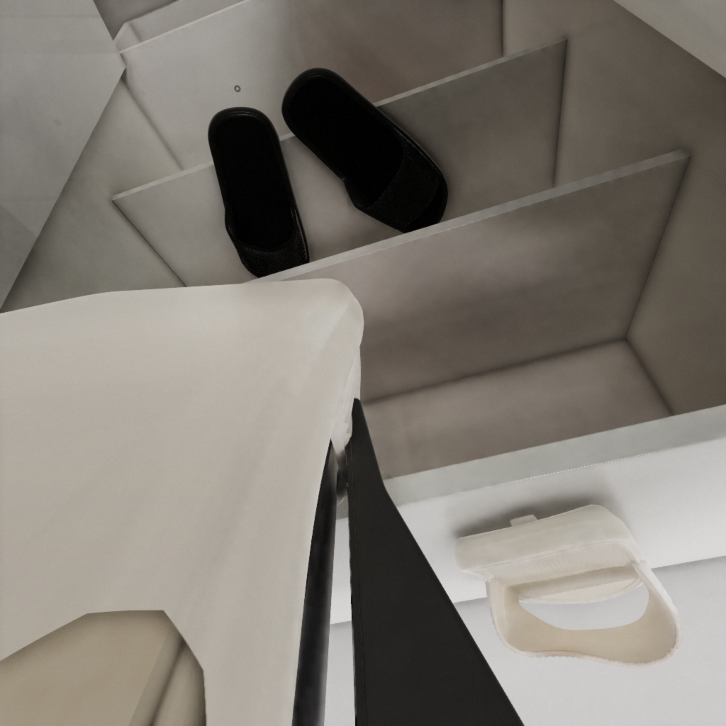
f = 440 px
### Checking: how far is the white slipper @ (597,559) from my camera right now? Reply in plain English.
About 254 mm from the camera.

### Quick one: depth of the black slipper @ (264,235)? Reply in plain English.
Roughly 618 mm.

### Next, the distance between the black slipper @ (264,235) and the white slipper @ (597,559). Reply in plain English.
It's about 542 mm.

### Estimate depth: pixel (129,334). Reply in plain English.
About 65 mm.

